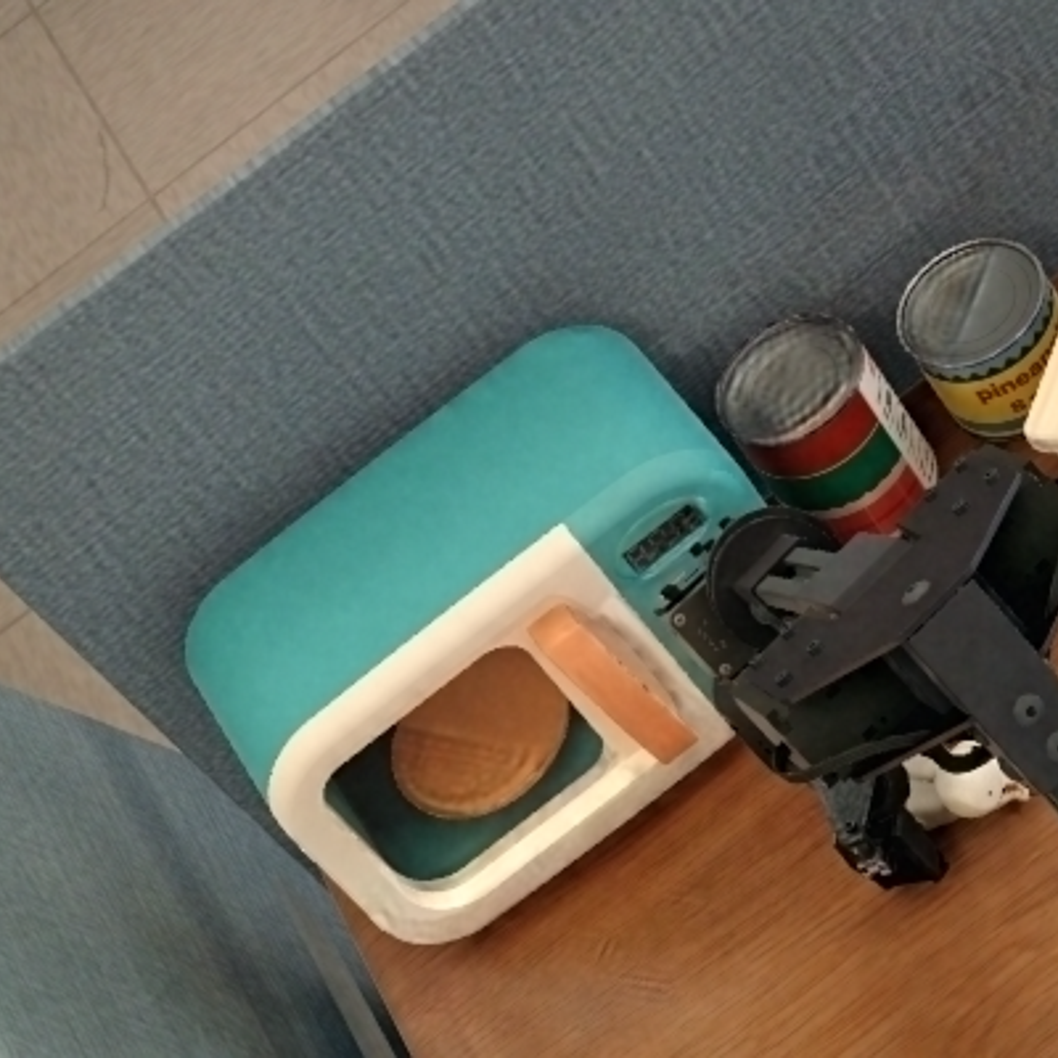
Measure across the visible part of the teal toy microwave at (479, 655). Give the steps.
Physical span ≈ 21.6 cm
Edges: (275, 815), (732, 459)
Span in the image = sqrt((732 - 275)^2 + (815 - 459)^2) = 579 px
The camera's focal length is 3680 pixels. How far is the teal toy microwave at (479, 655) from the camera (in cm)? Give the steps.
Depth = focal length * physical span / span in the image = 3680 * 21.6 / 579 = 137.3 cm
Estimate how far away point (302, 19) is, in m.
2.952
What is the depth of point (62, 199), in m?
2.967
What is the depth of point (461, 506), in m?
1.391
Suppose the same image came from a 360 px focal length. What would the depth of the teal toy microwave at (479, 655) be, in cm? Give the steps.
Depth = focal length * physical span / span in the image = 360 * 21.6 / 579 = 13.4 cm
